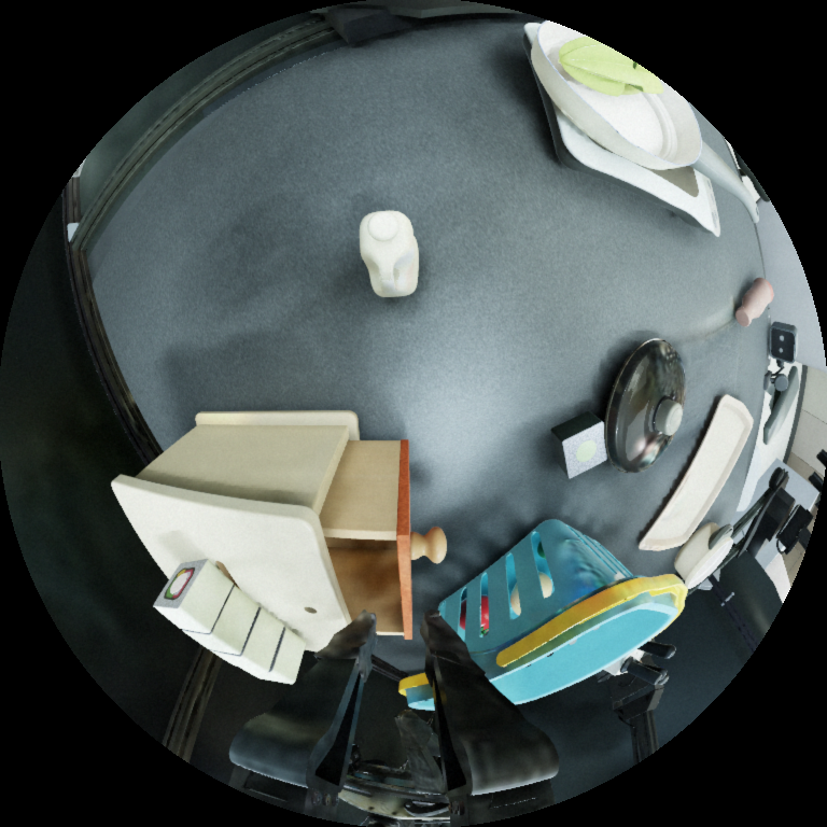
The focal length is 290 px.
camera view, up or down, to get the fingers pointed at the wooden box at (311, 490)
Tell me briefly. Up from the camera's view.
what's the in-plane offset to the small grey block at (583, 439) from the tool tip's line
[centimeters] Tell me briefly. Shift 12.7 centimetres right and 4.7 centimetres up.
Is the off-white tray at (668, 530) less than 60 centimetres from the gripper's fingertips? Yes.
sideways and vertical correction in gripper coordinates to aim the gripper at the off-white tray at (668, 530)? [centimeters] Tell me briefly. Move the gripper 35.4 centimetres right and 10.6 centimetres down.
